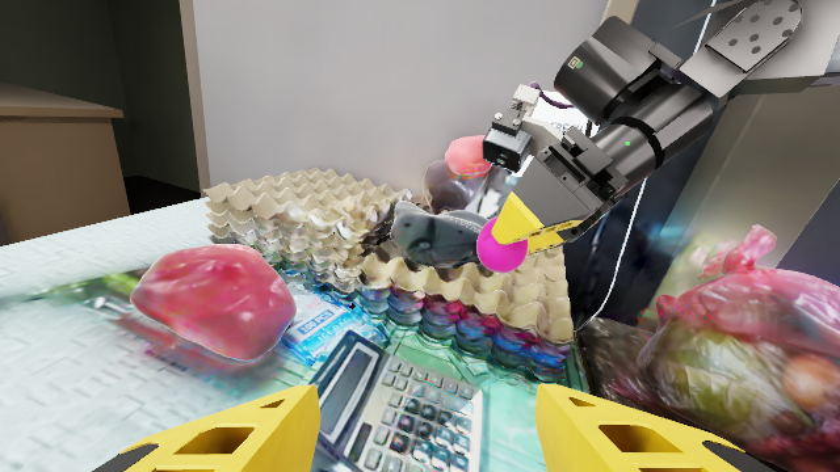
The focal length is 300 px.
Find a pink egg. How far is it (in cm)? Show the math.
Location: (503, 260)
Opposite edges: (480, 233), (520, 264)
Size in pixels = √((520 - 480)² + (264 - 233)²) = 51 px
Actual size ≈ 4.2 cm
Distance = focal length · actual size / size in pixels = 300 · 4.2 / 51 = 24.7 cm
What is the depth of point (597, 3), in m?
0.500
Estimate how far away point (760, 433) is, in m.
0.378
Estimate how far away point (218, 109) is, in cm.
76.3
